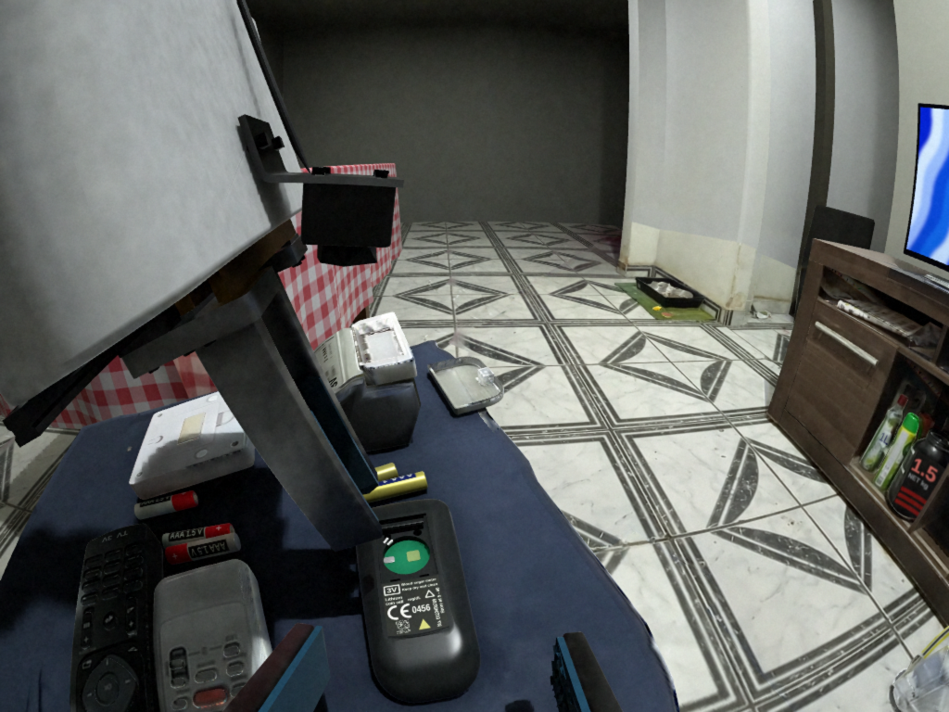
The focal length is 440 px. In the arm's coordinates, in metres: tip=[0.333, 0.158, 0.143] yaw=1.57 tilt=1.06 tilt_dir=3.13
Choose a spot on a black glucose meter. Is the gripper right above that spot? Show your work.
Black glucose meter: at (402, 640)
Where the gripper would land: (443, 708)
Gap right in the image ≈ -0.015 m
Gap up in the image ≈ 0.020 m
Image right, in the arm's axes = (cos(yaw), sin(yaw)) = (cos(1.57), sin(1.57)) = (0.001, 1.000)
Image up, in the arm's axes = (-sin(yaw), cos(yaw)) = (-1.000, 0.001)
Move = gap right × image right + gap up × image up = -0.015 × (0.001, 1.000) + 0.020 × (-1.000, 0.001) = (-0.020, -0.015) m
Goal = tip + move = (0.333, 0.158) + (-0.020, -0.015) = (0.313, 0.143) m
Distance to move = √((-0.020)² + (-0.015)²) = 0.025 m
Lined up (within 0.02 m)? 0.025 ≥ 0.02, so no
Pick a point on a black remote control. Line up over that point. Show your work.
Black remote control: at (116, 595)
Where the gripper would land: (443, 708)
Gap right in the image ≈ -0.150 m
Gap up in the image ≈ 0.014 m
Image right, in the arm's axes = (cos(yaw), sin(yaw)) = (cos(1.57), sin(1.57)) = (0.001, 1.000)
Image up, in the arm's axes = (-sin(yaw), cos(yaw)) = (-1.000, 0.001)
Move = gap right × image right + gap up × image up = -0.150 × (0.001, 1.000) + 0.014 × (-1.000, 0.001) = (-0.014, -0.150) m
Goal = tip + move = (0.333, 0.158) + (-0.014, -0.150) = (0.319, 0.008) m
Distance to move = √((-0.014)² + (-0.150)²) = 0.151 m
Lined up before moving (within 0.02 m)? 0.151 ≥ 0.02, so no
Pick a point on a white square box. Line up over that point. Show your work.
White square box: at (223, 447)
Where the gripper would land: (443, 708)
Gap right in the image ≈ -0.134 m
Gap up in the image ≈ 0.121 m
Image right, in the arm's axes = (cos(yaw), sin(yaw)) = (cos(1.57), sin(1.57)) = (0.001, 1.000)
Image up, in the arm's axes = (-sin(yaw), cos(yaw)) = (-1.000, 0.001)
Move = gap right × image right + gap up × image up = -0.134 × (0.001, 1.000) + 0.121 × (-1.000, 0.001) = (-0.121, -0.134) m
Goal = tip + move = (0.333, 0.158) + (-0.121, -0.134) = (0.212, 0.024) m
Distance to move = √((-0.121)² + (-0.134)²) = 0.181 m
Lined up before moving (within 0.02 m)? 0.181 ≥ 0.02, so no
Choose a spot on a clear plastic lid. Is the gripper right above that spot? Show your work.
Clear plastic lid: at (471, 377)
Where the gripper would land: (443, 708)
Gap right in the image ≈ 0.009 m
Gap up in the image ≈ 0.228 m
Image right, in the arm's axes = (cos(yaw), sin(yaw)) = (cos(1.57), sin(1.57)) = (0.001, 1.000)
Image up, in the arm's axes = (-sin(yaw), cos(yaw)) = (-1.000, 0.001)
Move = gap right × image right + gap up × image up = 0.009 × (0.001, 1.000) + 0.228 × (-1.000, 0.001) = (-0.228, 0.009) m
Goal = tip + move = (0.333, 0.158) + (-0.228, 0.009) = (0.105, 0.167) m
Distance to move = √((-0.228)² + 0.009²) = 0.228 m
Lined up (within 0.02 m)? 0.228 ≥ 0.02, so no
